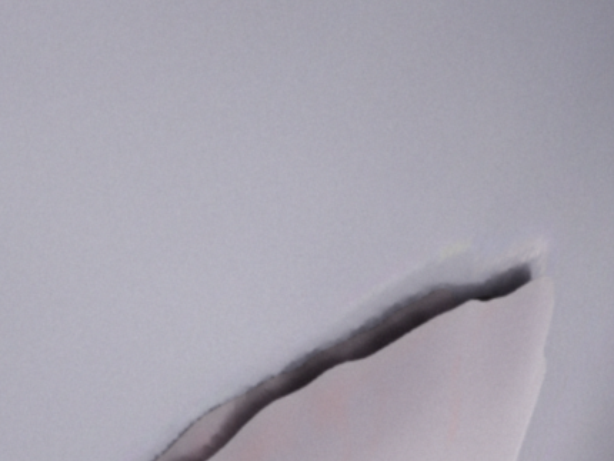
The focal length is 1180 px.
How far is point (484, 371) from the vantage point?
385 millimetres

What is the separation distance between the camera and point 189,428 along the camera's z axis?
30.5cm

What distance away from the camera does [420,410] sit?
0.354m

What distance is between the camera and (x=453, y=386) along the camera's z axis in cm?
36.8

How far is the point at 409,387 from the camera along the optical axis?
13.88 inches

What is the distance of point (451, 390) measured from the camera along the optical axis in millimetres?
367

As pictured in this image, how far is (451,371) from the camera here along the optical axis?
368mm
